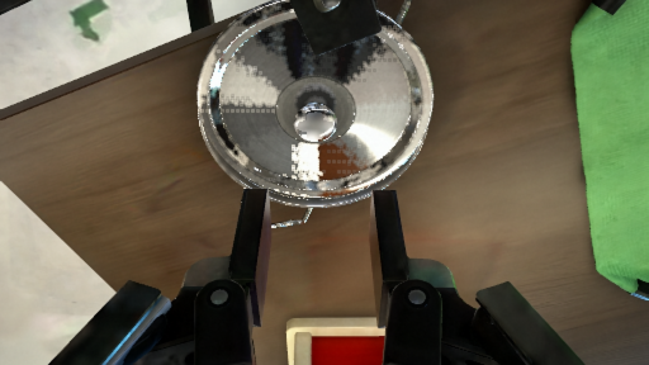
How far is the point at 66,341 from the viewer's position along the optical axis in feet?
5.33

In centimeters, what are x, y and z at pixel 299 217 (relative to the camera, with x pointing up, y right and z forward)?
(-2.0, -1.4, 29.6)

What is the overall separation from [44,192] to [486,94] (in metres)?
0.24

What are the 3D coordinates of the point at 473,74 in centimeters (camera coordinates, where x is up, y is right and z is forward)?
(5.1, 7.0, 23.8)

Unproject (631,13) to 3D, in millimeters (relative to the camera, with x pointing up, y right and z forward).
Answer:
(73, 132, 218)

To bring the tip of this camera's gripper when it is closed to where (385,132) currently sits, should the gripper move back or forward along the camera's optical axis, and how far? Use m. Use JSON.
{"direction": "forward", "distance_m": 0.059}

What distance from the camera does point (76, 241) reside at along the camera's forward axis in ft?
1.01

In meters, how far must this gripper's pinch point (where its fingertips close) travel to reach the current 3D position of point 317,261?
0.16

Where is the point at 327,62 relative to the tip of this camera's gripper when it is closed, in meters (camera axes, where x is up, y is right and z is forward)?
(0.055, 0.002, 0.035)

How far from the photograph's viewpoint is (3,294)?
1473 mm

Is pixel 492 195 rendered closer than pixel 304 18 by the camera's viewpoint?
No

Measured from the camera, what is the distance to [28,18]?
0.95 meters

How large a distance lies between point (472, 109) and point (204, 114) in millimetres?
129

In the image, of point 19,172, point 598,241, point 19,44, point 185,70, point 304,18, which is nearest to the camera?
point 304,18

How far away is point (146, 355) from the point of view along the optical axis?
0.379 feet

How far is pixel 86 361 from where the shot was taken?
10.3cm

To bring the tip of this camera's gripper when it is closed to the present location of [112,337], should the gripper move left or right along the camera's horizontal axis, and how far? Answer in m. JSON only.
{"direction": "left", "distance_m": 0.043}

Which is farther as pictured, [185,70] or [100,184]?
[100,184]

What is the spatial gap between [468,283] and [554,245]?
59 mm

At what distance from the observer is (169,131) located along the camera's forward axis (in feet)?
0.84

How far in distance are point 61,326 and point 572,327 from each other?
5.236ft

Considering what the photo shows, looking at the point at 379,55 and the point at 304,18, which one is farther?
the point at 379,55

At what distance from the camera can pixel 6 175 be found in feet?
0.90

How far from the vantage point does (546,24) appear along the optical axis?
22.3cm

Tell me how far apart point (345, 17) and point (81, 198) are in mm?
231

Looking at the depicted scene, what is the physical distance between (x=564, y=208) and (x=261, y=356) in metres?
0.24

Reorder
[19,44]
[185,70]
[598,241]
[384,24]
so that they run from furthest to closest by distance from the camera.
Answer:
1. [19,44]
2. [598,241]
3. [185,70]
4. [384,24]
